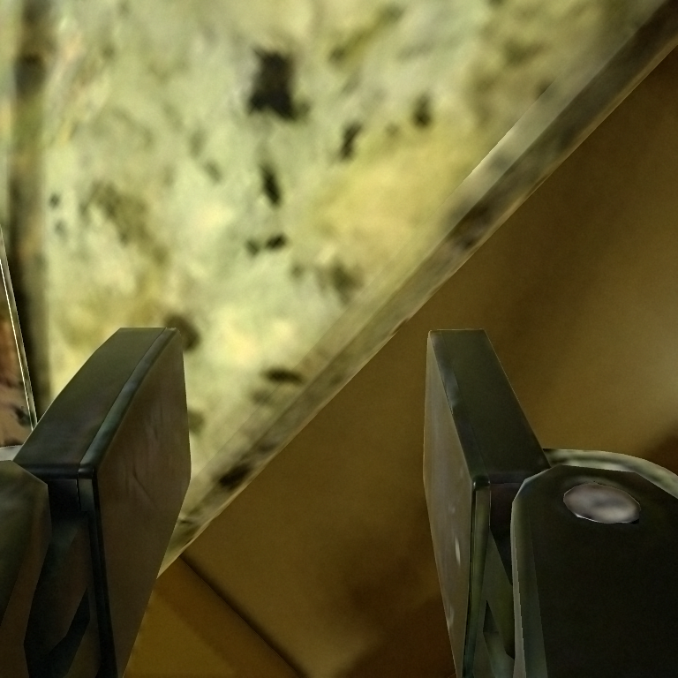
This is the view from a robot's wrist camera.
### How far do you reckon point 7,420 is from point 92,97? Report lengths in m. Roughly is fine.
0.08

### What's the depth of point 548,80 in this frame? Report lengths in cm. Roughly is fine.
13

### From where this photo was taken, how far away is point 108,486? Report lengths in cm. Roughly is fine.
6

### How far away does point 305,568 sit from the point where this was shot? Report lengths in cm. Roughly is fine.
41

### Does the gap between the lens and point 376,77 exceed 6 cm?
yes

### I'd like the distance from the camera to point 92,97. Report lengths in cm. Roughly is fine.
16

